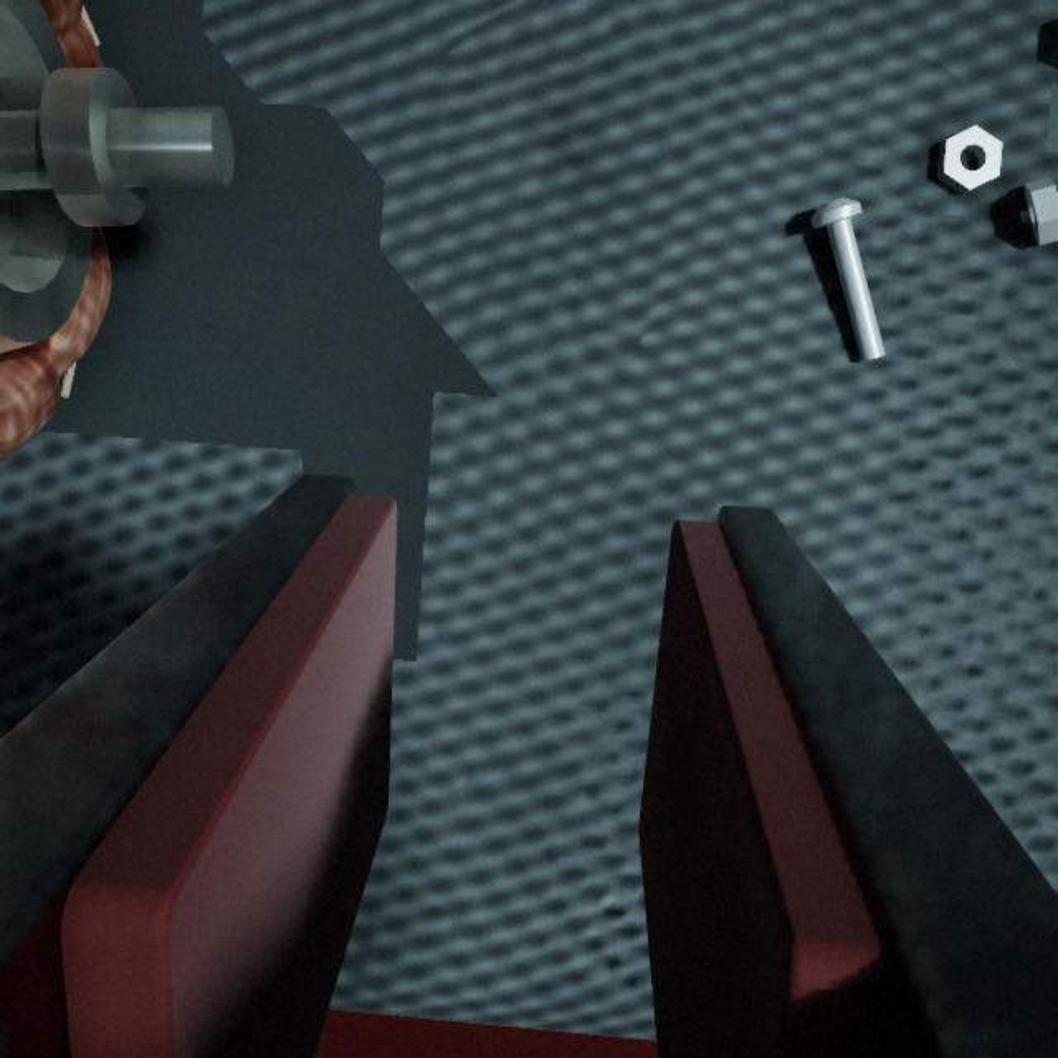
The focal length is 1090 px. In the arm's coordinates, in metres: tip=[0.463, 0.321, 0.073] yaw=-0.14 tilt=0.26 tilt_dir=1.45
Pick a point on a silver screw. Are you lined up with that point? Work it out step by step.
Silver screw: pixel (845, 240)
Spot straight below the gripper: (544, 561)
Offset right in the image ≈ 0.036 m
Offset up in the image ≈ 0.046 m
Image right, in the arm's axes = (cos(yaw), sin(yaw)) = (cos(-0.14), sin(-0.14)) = (0.990, -0.140)
Image up, in the arm's axes = (-sin(yaw), cos(yaw)) = (0.140, 0.990)
Move = offset right · image right + offset up · image up = 0.036 · (0.990, -0.140) + 0.046 · (0.140, 0.990) = (0.042, 0.040) m
New position = tip + move = (0.463, 0.321) + (0.042, 0.040) = (0.505, 0.361) m
Length of the move = √(0.042² + 0.040²) = 0.058 m
Lined up (within 0.02 m)? 0.058 ≥ 0.02, so no
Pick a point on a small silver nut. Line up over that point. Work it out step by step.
Small silver nut: pixel (992, 147)
Spot straight below the gripper: (544, 561)
Offset right in the image ≈ 0.055 m
Offset up in the image ≈ 0.060 m
Image right, in the arm's axes = (cos(yaw), sin(yaw)) = (cos(-0.14), sin(-0.14)) = (0.990, -0.140)
Image up, in the arm's axes = (-sin(yaw), cos(yaw)) = (0.140, 0.990)
Move = offset right · image right + offset up · image up = 0.055 · (0.990, -0.140) + 0.060 · (0.140, 0.990) = (0.063, 0.052) m
New position = tip + move = (0.463, 0.321) + (0.063, 0.052) = (0.526, 0.373) m
Length of the move = √(0.063² + 0.052²) = 0.082 m
Lined up before the move (within 0.02 m)? 0.082 ≥ 0.02, so no
